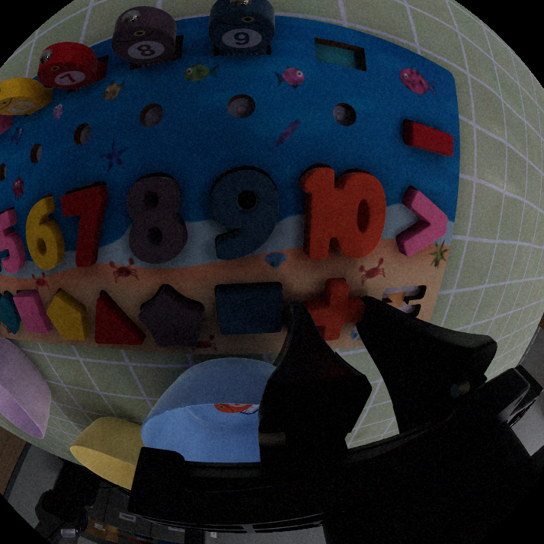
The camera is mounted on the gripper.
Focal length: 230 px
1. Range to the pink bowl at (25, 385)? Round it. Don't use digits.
four inches
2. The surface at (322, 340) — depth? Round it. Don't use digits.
three inches
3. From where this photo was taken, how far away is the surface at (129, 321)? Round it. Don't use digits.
four inches
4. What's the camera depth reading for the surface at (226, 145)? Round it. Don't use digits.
three inches
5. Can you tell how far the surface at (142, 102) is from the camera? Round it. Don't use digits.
three inches
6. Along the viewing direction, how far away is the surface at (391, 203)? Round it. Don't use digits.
four inches
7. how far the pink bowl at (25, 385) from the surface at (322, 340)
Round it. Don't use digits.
nine inches
